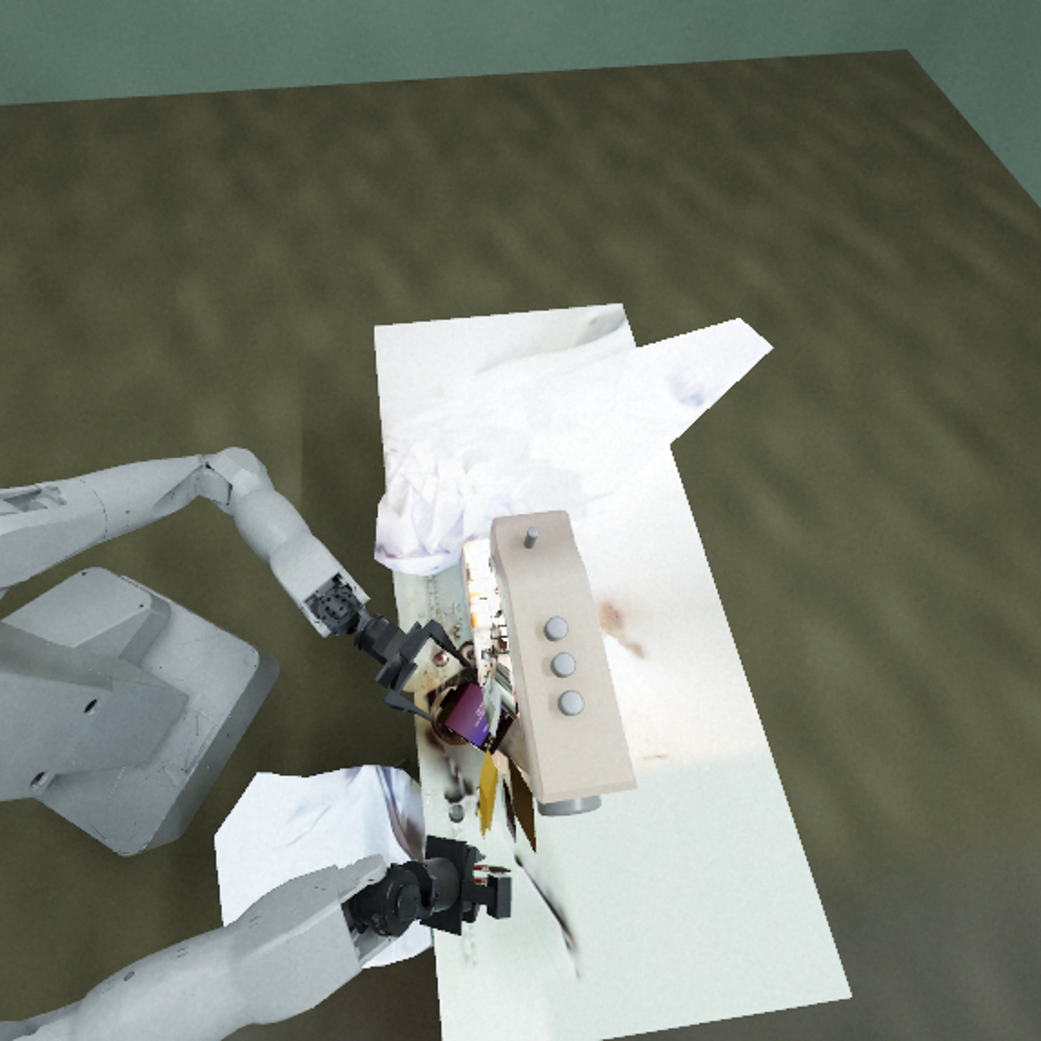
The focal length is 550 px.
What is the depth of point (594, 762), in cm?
59.6
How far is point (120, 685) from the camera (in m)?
1.09
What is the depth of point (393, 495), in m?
1.06
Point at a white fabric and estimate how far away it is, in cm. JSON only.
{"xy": [426, 515], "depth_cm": 104.2}
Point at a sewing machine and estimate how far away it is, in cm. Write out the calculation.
Location: (564, 678)
Opposite edges: (523, 514), (559, 815)
Span in the image = √((559 - 523)² + (815 - 514)²) = 303 px
True span ≈ 37.7 cm
Distance = focal length × true span / span in the image = 550 × 37.7 / 303 = 68.4 cm
